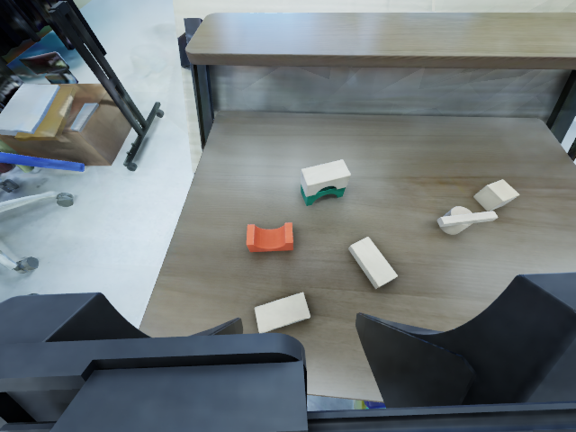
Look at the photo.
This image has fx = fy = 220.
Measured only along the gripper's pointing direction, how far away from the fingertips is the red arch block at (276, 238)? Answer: About 16.1 centimetres along the axis.
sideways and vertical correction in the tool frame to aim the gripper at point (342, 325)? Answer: Move the gripper 5.7 centimetres right and 10.4 centimetres down.
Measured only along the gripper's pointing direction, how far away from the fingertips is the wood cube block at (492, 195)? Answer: About 19.1 centimetres along the axis.
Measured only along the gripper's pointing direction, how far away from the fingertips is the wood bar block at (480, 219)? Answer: About 14.6 centimetres along the axis.
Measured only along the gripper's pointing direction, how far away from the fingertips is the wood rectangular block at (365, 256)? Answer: About 13.2 centimetres along the axis.
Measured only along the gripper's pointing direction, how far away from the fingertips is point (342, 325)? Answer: About 7.8 centimetres along the axis.
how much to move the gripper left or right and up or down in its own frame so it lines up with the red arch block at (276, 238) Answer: It's 2.0 centimetres left and 3.4 centimetres down.
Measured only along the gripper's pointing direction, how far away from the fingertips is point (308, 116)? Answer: About 38.8 centimetres along the axis.
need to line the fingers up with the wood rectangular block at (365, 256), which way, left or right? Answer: Should be right.
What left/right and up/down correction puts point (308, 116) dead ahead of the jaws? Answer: Slide 3.8 centimetres right and 11.0 centimetres up.
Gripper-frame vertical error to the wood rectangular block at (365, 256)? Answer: Shift 4.6 centimetres down.
